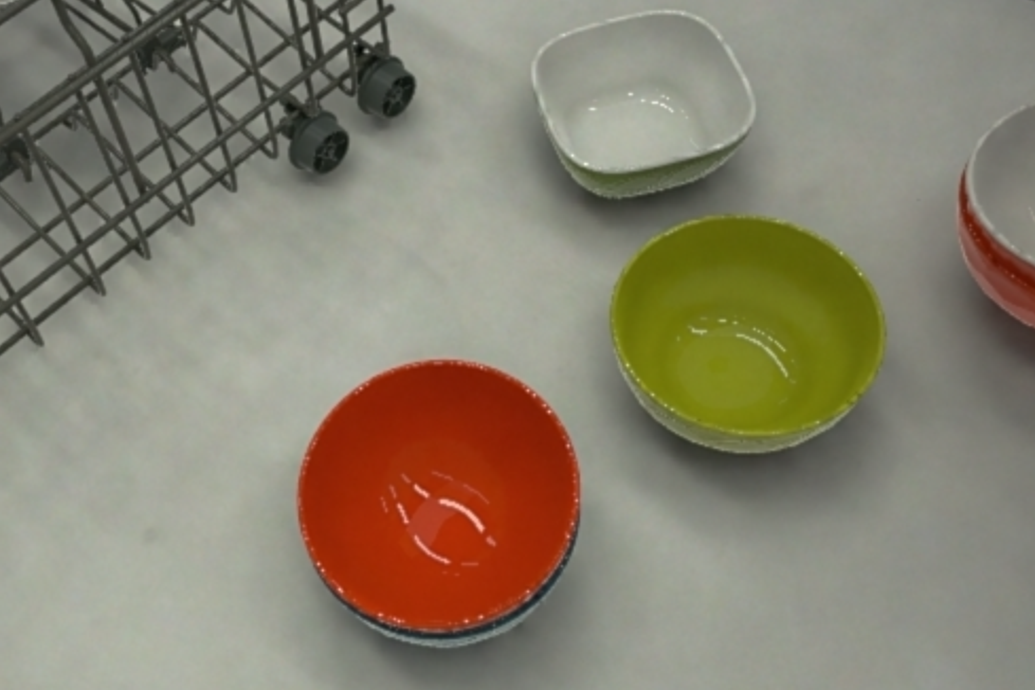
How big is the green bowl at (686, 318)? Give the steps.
True size ≈ 11.5 cm
Edge pixels: (653, 239), (835, 421)
Size in the image = √((835 − 653)² + (421 − 239)²) = 257 px
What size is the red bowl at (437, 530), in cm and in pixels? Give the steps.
True size ≈ 11.3 cm
Edge pixels: (340, 594), (539, 396)
Size in the image = √((539 − 340)² + (594 − 396)²) = 281 px
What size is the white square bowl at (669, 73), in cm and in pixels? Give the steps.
True size ≈ 10.3 cm
Edge pixels: (546, 128), (744, 74)
Size in the image = √((744 − 546)² + (128 − 74)²) = 205 px
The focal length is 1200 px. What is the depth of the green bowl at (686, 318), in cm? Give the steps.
Distance = focal length × true size / size in the image = 1200 × 11.5 / 257 = 53.7 cm
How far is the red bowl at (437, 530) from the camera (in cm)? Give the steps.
Distance = focal length × true size / size in the image = 1200 × 11.3 / 281 = 48.3 cm
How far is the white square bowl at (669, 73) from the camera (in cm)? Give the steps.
Distance = focal length × true size / size in the image = 1200 × 10.3 / 205 = 60.3 cm
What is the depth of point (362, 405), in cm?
51.2
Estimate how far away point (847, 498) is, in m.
0.523
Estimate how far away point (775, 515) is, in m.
0.523
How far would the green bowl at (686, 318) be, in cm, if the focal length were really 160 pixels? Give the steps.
Distance = focal length × true size / size in the image = 160 × 11.5 / 257 = 7.2 cm
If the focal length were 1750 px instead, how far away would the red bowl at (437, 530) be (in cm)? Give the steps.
Distance = focal length × true size / size in the image = 1750 × 11.3 / 281 = 70.4 cm
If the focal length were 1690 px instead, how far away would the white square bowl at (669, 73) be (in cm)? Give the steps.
Distance = focal length × true size / size in the image = 1690 × 10.3 / 205 = 84.9 cm
